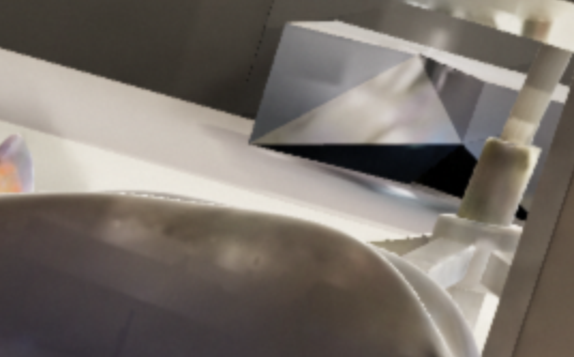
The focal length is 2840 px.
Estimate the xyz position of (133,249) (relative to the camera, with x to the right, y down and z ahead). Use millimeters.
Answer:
(-65, 30, 1212)

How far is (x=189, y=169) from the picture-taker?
360.7cm

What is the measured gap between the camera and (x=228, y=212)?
4.003ft

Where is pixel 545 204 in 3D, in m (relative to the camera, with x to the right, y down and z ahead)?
(0.139, 0.014, 1.540)

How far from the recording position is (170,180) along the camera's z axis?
346.7 cm

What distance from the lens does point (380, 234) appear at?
3.563m

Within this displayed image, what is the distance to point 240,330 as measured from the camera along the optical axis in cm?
119.1

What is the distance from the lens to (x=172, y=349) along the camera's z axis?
1200 millimetres

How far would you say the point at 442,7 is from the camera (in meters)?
2.443

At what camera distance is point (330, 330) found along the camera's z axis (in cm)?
118.3

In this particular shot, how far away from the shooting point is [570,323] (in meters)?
1.511

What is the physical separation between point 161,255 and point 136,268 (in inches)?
0.48

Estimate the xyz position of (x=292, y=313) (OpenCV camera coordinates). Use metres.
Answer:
(0.002, 0.056, 1.187)

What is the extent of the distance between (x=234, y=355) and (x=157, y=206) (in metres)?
0.079
